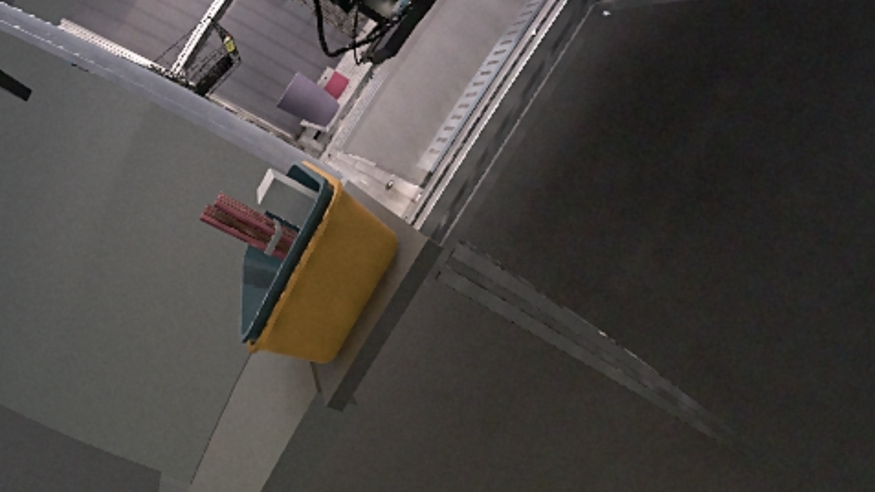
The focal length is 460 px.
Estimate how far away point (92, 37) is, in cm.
101.4
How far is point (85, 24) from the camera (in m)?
1.006
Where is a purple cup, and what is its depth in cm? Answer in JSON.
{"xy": [316, 100], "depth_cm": 77.1}
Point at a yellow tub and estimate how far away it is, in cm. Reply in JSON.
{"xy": [325, 265], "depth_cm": 27.0}
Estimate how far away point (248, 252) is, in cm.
46.1
